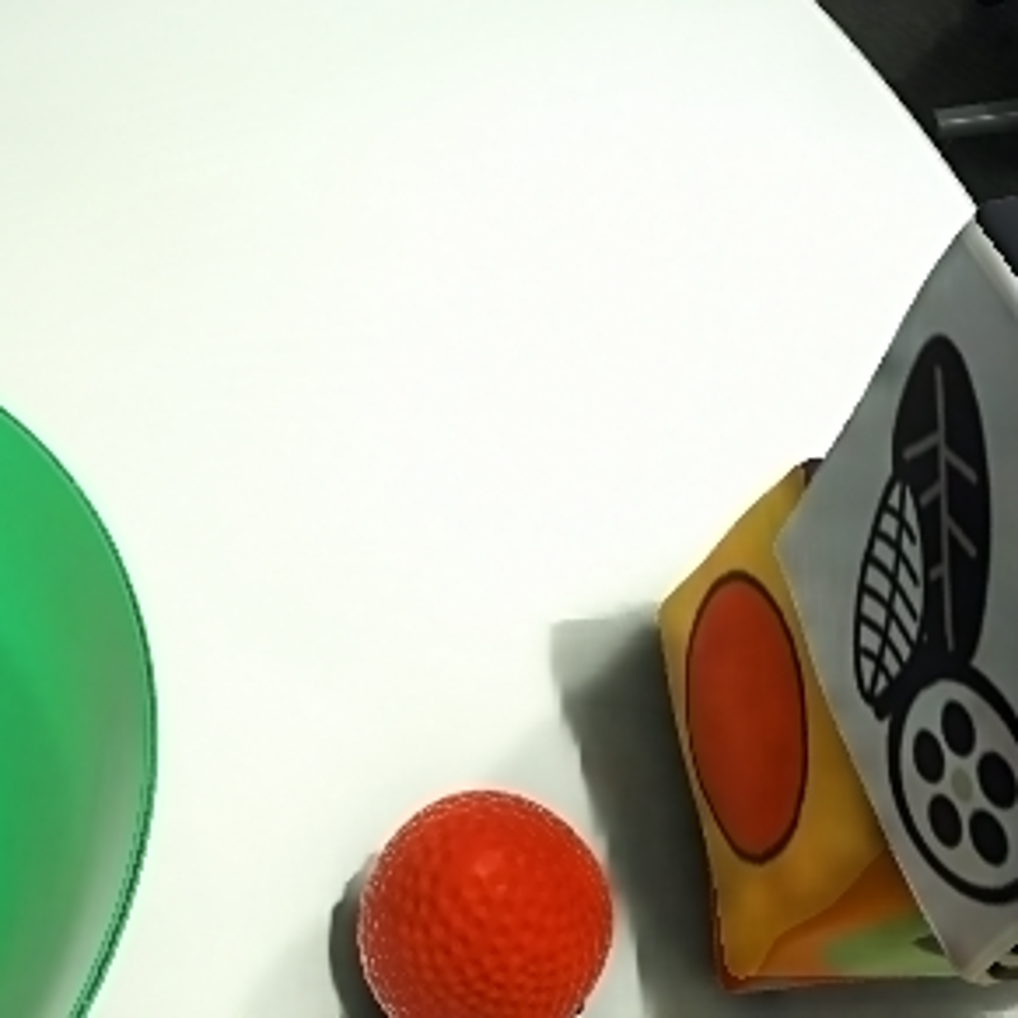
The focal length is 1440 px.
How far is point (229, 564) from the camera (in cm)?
31.7
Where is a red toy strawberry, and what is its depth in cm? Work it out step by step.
Location: (446, 907)
Opposite edges: (360, 904), (611, 904)
Size in pixels = 611 − 360 = 251 px
Physical size ≈ 4.3 cm
Depth = focal length × physical size ÷ size in pixels = 1440 × 4.3 ÷ 251 = 24.7 cm
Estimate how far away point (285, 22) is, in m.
0.433
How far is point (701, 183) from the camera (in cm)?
41.6
